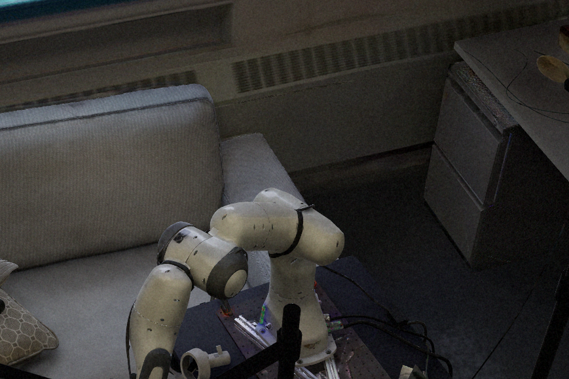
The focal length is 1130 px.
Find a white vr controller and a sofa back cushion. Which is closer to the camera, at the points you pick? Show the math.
White vr controller: at (211, 360), depth ≈ 282.0 cm
Sofa back cushion: at (124, 180), depth ≈ 355.4 cm
Compare the depths: 282.0 < 355.4
Answer: white vr controller
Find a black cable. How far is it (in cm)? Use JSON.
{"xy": [413, 345], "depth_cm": 288.1}
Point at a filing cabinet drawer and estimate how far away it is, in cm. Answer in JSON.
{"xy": [472, 152], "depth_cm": 389.1}
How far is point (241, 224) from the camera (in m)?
2.421
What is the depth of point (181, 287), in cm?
236.2
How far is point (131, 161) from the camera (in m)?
3.546
